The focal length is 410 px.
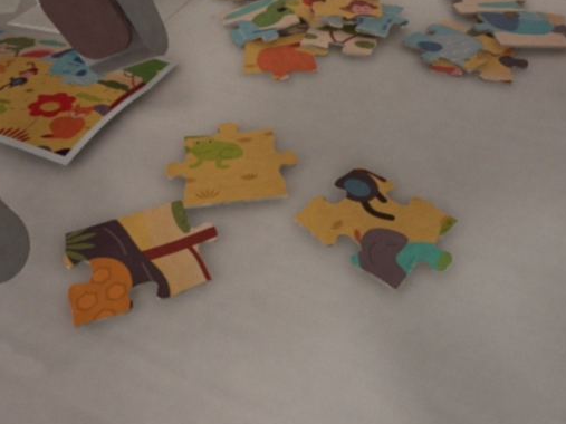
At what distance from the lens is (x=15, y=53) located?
1.006 feet

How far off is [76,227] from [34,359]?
6.7cm

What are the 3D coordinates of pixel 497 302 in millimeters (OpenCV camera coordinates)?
(87, 37, 169)

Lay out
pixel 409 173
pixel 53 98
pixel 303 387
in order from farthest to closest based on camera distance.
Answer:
pixel 53 98 → pixel 409 173 → pixel 303 387

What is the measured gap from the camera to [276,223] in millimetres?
197

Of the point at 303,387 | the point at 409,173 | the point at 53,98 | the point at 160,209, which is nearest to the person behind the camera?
the point at 303,387

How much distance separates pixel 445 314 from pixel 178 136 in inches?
6.81

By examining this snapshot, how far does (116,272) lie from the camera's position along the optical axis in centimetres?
17.5

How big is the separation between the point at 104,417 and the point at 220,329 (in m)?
0.05

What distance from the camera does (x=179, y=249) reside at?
0.602ft

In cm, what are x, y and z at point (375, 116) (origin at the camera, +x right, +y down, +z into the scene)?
(5.7, -5.8, 25.5)

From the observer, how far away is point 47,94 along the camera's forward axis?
0.865ft

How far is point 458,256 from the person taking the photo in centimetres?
18.4

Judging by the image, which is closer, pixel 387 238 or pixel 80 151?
pixel 387 238

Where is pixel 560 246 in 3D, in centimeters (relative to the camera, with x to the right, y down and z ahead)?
(12.5, 1.6, 18.8)

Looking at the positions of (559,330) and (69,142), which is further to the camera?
(69,142)

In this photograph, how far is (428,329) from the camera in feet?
0.53

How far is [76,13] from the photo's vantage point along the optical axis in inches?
6.25

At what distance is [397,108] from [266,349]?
17.6cm

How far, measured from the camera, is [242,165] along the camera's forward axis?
0.721 ft

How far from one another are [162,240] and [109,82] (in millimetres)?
147

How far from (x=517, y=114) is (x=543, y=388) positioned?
17.2 centimetres

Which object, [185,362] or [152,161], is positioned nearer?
[185,362]
